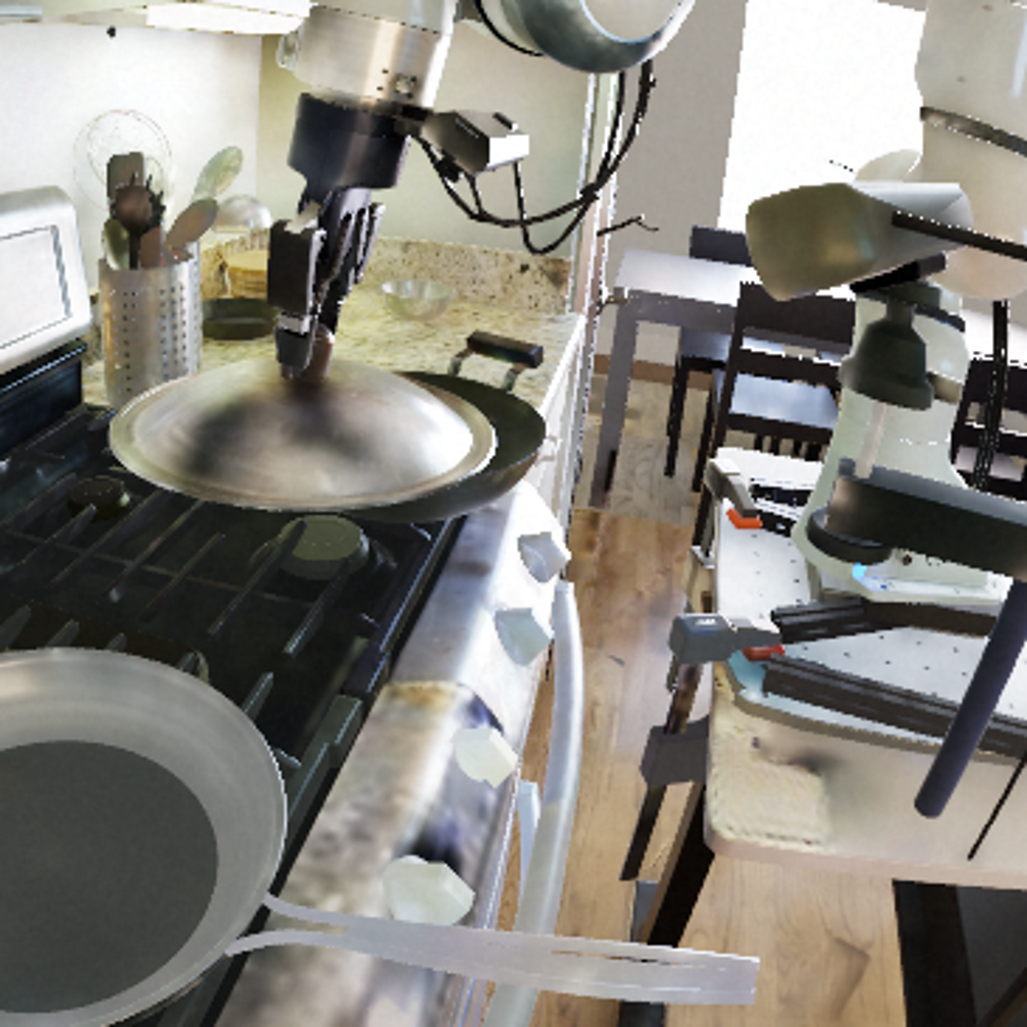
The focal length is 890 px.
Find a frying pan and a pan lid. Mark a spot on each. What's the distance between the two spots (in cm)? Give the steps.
Frying pan: pixel (144, 834), depth: about 41.9 cm
Pan lid: pixel (375, 426), depth: about 54.5 cm
Gap across the image: about 24.8 cm
Depth gap = 54.5 - 41.9 = 12.6 cm
Straight-line distance = sqrt(gap across the image^2 + depth gap^2) = sqrt(24.8^2 + 12.6^2) = 27.8 cm
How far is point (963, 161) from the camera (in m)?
0.587
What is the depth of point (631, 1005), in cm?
118.7
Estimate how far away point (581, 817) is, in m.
1.688
